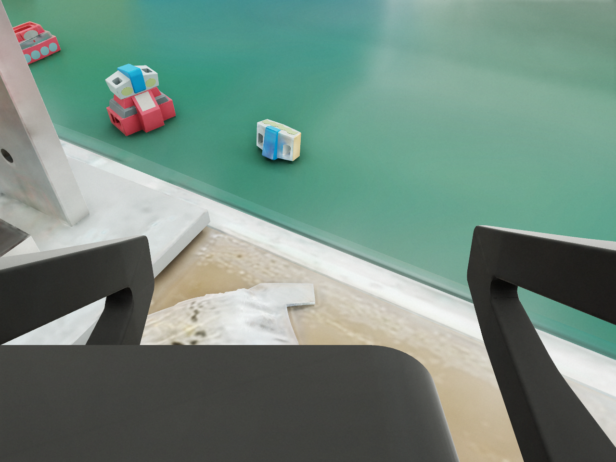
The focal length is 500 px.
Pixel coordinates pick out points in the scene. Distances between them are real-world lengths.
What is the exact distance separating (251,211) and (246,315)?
106 millimetres

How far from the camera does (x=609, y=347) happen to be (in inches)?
10.53

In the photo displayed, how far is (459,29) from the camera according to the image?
1.853 feet

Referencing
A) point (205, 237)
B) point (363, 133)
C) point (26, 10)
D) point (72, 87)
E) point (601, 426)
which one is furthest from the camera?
point (26, 10)

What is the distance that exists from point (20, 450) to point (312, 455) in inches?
0.78

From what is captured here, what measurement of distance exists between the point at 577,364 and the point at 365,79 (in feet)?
1.07

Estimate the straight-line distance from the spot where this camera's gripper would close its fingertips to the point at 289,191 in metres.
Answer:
0.25

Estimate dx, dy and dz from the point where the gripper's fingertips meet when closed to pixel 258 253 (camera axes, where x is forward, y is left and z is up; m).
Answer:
(0.195, 0.031, -0.008)

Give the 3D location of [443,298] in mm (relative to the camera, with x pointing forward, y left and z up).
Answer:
(286, -77, -38)

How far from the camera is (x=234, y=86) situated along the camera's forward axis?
0.48 m

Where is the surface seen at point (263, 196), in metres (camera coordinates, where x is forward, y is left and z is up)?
(0.364, 0.033, 0.025)

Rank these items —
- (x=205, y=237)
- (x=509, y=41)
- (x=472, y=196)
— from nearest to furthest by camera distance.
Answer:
1. (x=205, y=237)
2. (x=472, y=196)
3. (x=509, y=41)

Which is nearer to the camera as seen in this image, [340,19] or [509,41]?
[509,41]

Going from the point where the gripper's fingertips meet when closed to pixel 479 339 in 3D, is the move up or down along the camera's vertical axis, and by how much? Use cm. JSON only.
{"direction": "down", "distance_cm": 5.1}

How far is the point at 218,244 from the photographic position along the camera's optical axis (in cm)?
32.1

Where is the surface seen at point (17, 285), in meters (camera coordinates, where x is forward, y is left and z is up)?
(0.068, 0.039, -0.007)

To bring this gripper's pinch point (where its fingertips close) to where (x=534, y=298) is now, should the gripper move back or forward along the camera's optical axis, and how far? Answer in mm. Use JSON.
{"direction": "forward", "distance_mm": 172}

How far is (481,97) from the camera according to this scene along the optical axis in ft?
1.50

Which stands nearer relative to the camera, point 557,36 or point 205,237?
point 205,237

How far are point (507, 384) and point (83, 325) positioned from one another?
22.3 centimetres

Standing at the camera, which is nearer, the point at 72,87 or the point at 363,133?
the point at 363,133

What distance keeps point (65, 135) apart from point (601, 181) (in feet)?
1.40

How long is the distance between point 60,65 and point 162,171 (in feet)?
0.77

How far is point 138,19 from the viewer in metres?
0.60

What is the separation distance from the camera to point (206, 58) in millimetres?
526

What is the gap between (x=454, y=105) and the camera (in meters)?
0.45

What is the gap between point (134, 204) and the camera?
0.33 m
